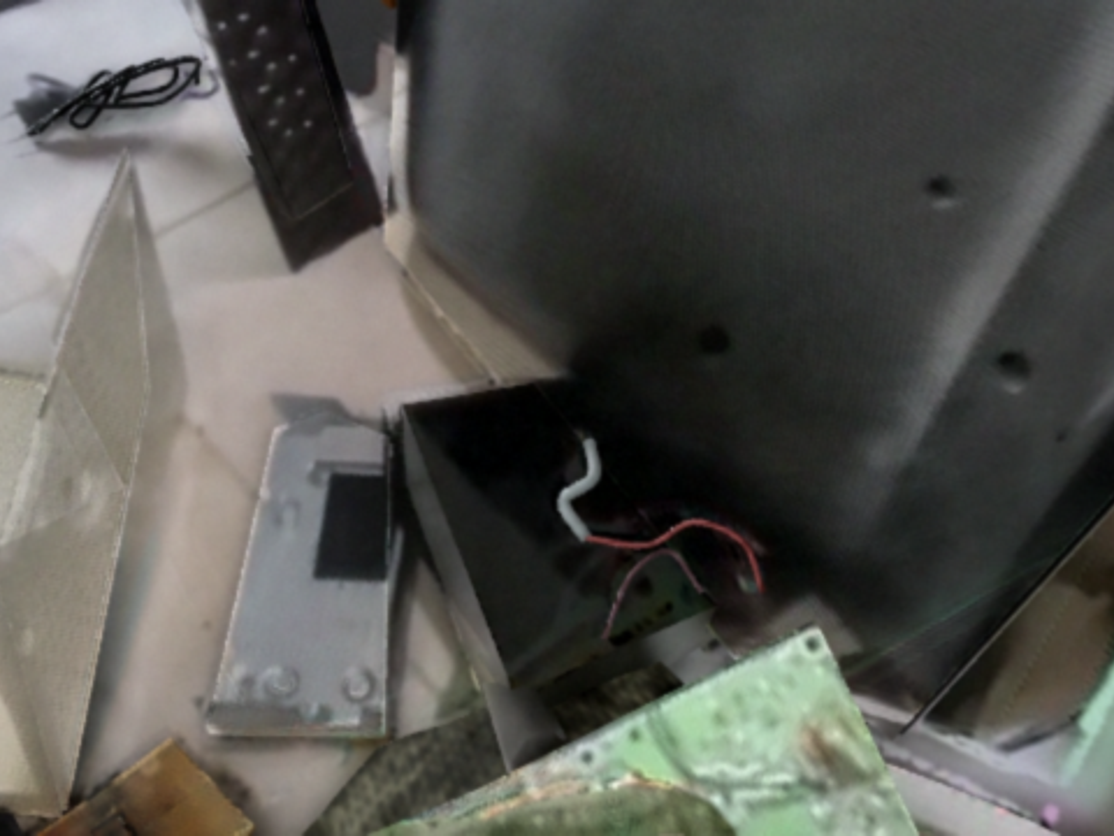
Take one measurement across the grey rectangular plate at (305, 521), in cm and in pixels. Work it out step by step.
Real size ≈ 7.2 cm
Edges: (241, 571), (387, 574)
Size in the image = sqrt((387 - 241)^2 + (574 - 571)^2) = 146 px
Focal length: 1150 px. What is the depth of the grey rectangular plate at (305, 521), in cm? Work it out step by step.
Distance from the camera = focal length * real size / size in the image = 1150 * 7.2 / 146 = 56.7 cm
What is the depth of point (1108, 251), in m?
0.331
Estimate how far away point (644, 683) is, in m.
0.549
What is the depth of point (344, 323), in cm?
69.8
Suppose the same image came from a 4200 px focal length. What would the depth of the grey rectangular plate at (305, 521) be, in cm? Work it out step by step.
Distance from the camera = focal length * real size / size in the image = 4200 * 7.2 / 146 = 207.1 cm
